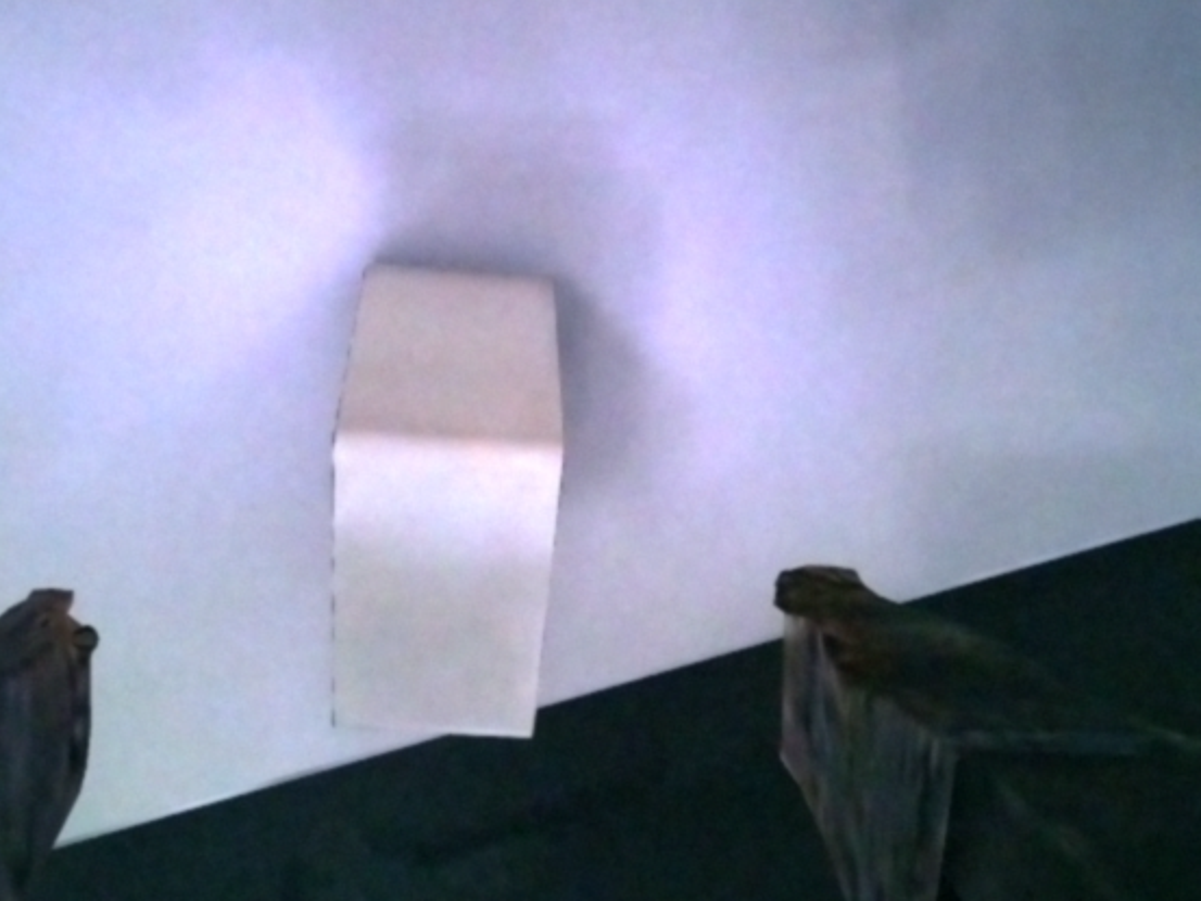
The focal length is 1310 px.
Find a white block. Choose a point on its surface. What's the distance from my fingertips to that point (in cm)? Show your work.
Where the fingertips would meet: at (432, 627), depth ≈ 9.6 cm
White block: at (402, 487), depth ≈ 11.8 cm
Forward = object depth − fingertip depth = 11.8 − 9.6 = 2.2 cm
Right of the fingertips ≈ -0.4 cm
Down from the fingertips ≈ -0.9 cm
Total distance = √(forward² + right² + down²) = √(2.2² + (-0.4)² + (-0.9)²) = 2.4 cm
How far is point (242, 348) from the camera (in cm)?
15.4
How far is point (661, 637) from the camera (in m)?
0.176
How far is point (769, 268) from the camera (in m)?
0.149
